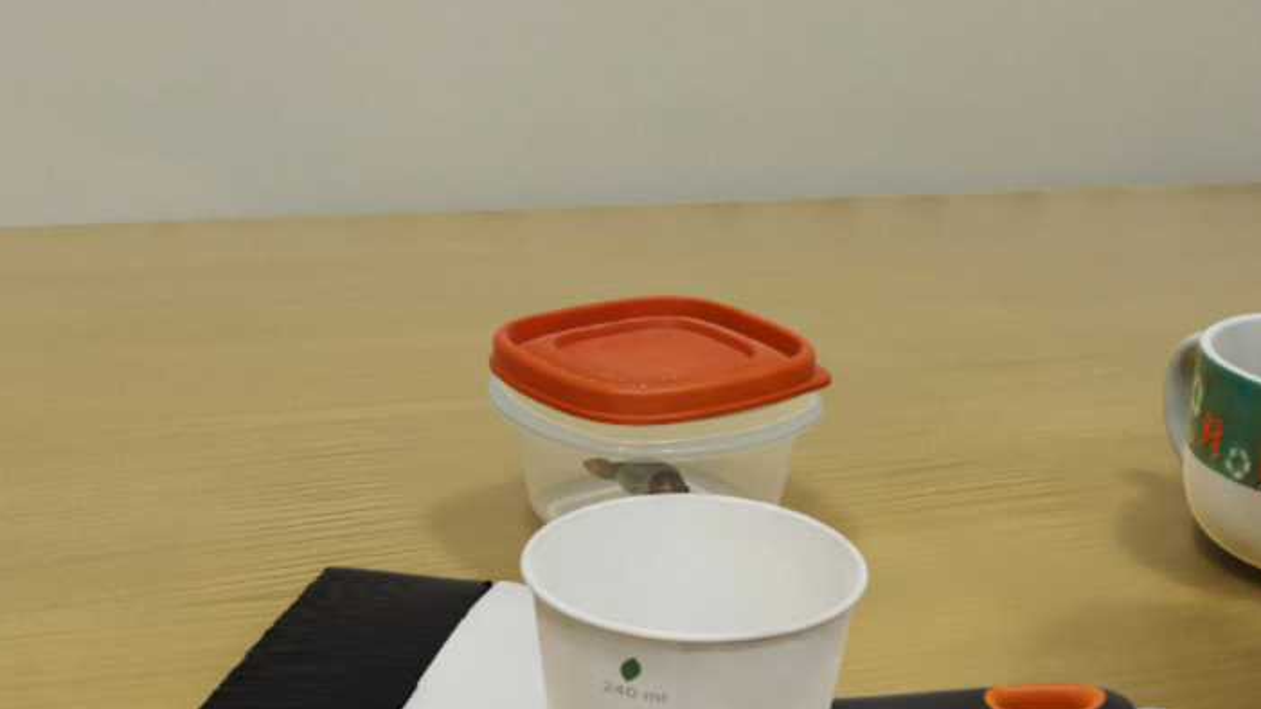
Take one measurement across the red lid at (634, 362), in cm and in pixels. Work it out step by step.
Physical size ≈ 12.3 cm
Edge pixels: (494, 375), (812, 346)
Size in pixels = √((812 − 494)² + (375 − 346)²) = 319 px
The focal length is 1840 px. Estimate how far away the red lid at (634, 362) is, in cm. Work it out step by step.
Distance = focal length × physical size ÷ size in pixels = 1840 × 12.3 ÷ 319 = 70.9 cm
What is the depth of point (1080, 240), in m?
1.239
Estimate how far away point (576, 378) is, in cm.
66.7
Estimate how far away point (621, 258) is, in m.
1.126
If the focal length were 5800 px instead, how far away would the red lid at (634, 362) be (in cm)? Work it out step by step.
Distance = focal length × physical size ÷ size in pixels = 5800 × 12.3 ÷ 319 = 223.6 cm
